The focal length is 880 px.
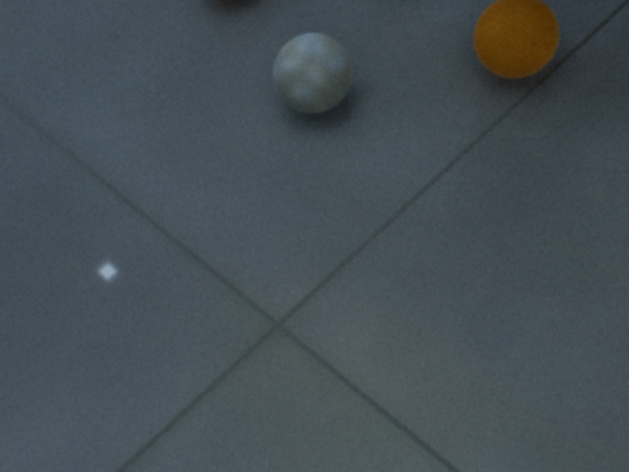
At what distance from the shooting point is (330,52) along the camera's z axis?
1.425 feet

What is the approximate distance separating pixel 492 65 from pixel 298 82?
95mm

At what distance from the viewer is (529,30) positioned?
16.63 inches

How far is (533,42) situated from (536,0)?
0.073 ft

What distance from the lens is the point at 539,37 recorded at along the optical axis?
42.4cm

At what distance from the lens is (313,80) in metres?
0.432

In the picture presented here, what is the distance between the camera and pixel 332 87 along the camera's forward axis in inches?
17.18

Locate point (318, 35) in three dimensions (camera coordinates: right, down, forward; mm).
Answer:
(2, -102, 441)

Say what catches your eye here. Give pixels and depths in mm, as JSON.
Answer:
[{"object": "orange ball", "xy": [526, 40], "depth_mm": 423}, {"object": "white ball", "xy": [302, 85], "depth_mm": 433}]

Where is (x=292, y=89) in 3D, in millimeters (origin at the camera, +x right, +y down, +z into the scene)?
(-11, -74, 437)

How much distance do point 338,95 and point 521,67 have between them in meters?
0.089

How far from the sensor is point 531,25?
1.386ft

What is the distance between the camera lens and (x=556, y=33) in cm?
43.1

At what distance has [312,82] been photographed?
43.2 cm

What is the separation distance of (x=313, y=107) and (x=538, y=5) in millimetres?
117
